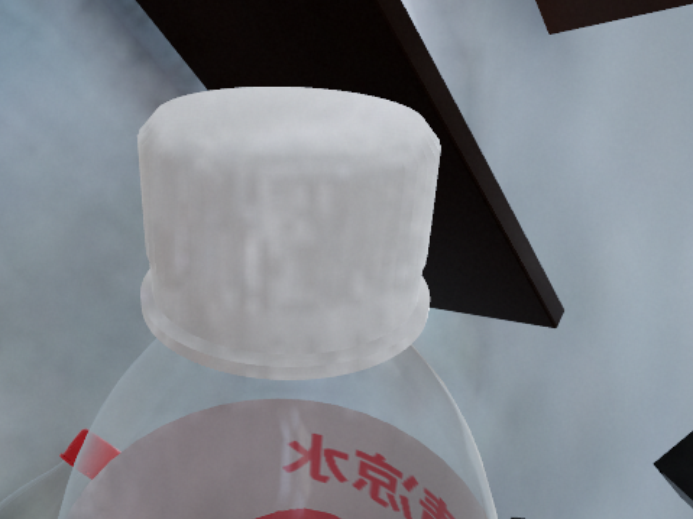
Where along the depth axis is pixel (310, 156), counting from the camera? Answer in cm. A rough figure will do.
approx. 5 centimetres
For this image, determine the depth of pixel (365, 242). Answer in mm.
approx. 55 millimetres
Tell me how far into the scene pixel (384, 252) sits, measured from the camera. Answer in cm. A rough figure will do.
approx. 6 centimetres
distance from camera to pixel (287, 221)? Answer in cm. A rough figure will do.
approx. 5 centimetres
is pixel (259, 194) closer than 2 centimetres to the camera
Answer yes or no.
no
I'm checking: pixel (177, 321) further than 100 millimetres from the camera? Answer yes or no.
no
